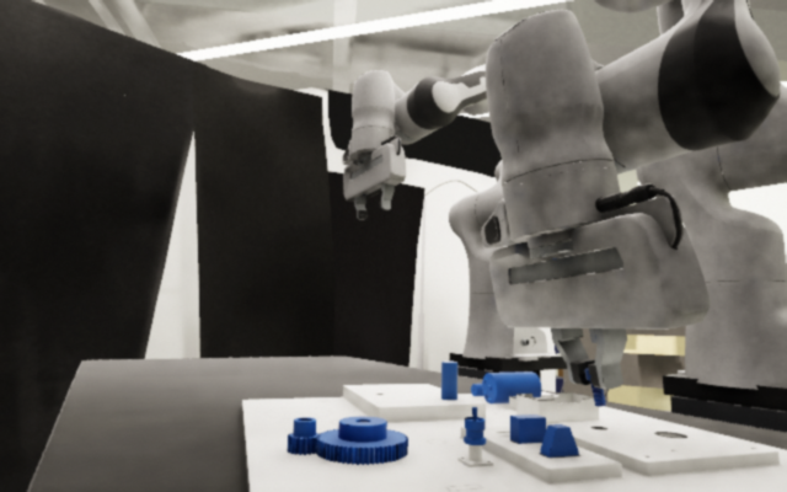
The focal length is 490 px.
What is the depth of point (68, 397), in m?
0.579
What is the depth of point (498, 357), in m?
1.034
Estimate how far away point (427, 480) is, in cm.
28.0
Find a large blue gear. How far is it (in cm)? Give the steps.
Location: (346, 445)
Opposite edges: (316, 440), (407, 440)
Apparent size = 407 - 316 = 91 px
Actual size ≈ 6.1 cm
Depth = focal length × actual size / apparent size = 490 × 6.1 / 91 = 32.8 cm
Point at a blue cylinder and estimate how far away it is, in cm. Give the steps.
Location: (448, 372)
Opposite edges: (449, 361), (449, 400)
Apparent size = 400 - 361 = 39 px
Actual size ≈ 3.7 cm
Depth = focal length × actual size / apparent size = 490 × 3.7 / 39 = 46.5 cm
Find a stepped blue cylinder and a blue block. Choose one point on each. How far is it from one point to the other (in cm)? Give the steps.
Stepped blue cylinder: pixel (472, 428), depth ≈ 31.5 cm
Blue block: pixel (556, 444), depth ≈ 30.2 cm
Gap across the image ≈ 4.9 cm
Depth gap = 31.5 - 30.2 = 1.3 cm
Straight-line distance = √(gap across the image² + depth gap²) = √(4.9² + 1.3²) = 5.1 cm
